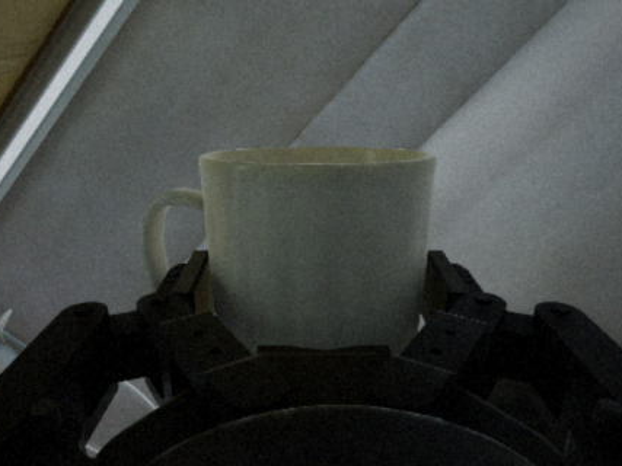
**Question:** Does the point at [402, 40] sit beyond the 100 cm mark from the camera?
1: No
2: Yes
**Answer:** 1

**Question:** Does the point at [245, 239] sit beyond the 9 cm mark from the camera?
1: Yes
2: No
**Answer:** 1

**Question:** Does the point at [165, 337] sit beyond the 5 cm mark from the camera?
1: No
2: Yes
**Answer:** 2

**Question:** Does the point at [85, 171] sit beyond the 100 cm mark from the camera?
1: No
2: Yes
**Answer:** 1

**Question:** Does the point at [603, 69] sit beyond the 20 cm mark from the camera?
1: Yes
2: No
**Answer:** 1

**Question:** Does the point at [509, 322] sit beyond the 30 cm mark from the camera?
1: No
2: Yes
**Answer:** 1

